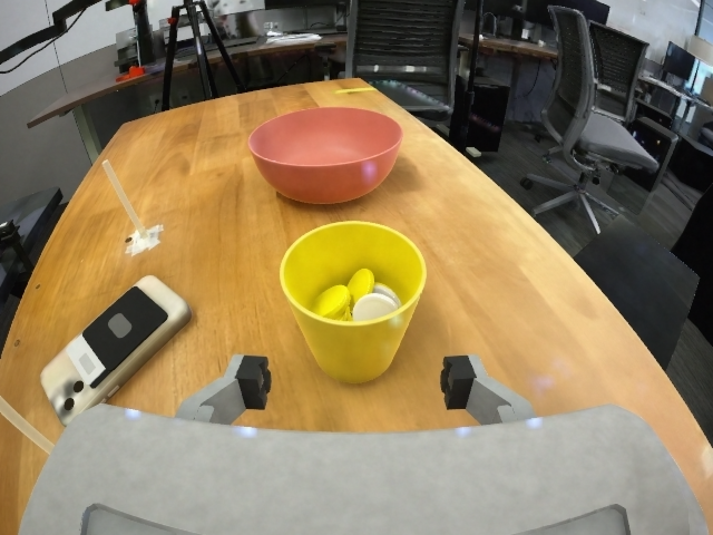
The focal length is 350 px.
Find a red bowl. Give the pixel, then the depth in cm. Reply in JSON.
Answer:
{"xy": [330, 146], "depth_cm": 44.0}

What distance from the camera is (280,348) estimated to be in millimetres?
241

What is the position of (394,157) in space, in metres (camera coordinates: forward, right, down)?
(0.344, 0.040, -0.113)

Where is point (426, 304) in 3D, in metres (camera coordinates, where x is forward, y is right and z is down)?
(0.269, 0.055, 0.029)

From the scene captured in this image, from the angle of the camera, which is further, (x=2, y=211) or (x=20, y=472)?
(x=2, y=211)

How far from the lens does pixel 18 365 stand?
0.21 meters

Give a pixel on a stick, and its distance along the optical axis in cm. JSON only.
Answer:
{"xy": [28, 427], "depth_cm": 11.5}

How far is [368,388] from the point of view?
219 millimetres

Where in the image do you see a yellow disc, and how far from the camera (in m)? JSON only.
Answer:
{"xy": [326, 304], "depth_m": 0.209}

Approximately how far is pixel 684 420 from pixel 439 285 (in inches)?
9.89

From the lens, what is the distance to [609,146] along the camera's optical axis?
3.706ft

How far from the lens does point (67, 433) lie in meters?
0.08

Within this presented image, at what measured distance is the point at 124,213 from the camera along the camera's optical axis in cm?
37.1

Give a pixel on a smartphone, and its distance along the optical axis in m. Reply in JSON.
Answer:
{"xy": [98, 368], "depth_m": 0.203}

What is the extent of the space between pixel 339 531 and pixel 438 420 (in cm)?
15.2

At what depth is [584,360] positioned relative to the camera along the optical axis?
22.4 cm

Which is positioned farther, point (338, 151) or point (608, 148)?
point (608, 148)

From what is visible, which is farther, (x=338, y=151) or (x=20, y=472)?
(x=338, y=151)

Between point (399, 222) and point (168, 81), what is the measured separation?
103.4 centimetres

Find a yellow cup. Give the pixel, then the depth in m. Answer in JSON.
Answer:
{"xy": [383, 247], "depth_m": 0.212}

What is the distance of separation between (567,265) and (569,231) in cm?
155.4

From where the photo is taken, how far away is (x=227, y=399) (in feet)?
0.40
